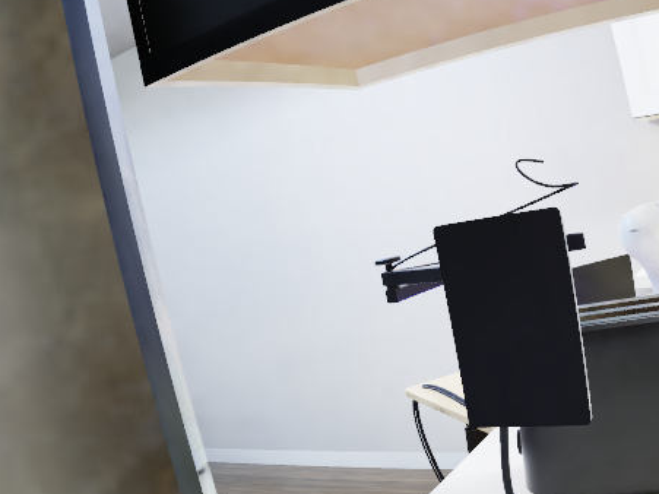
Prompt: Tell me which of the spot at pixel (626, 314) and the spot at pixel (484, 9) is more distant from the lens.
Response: spot at pixel (626, 314)

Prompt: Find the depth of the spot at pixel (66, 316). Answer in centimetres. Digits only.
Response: 52.7

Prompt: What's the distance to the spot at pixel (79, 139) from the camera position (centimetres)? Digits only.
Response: 56.4

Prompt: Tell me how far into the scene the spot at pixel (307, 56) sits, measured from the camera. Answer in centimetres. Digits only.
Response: 64.5

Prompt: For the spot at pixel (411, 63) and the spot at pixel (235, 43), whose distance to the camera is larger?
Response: spot at pixel (411, 63)

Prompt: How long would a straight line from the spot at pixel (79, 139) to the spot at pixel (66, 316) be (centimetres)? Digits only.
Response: 14.6

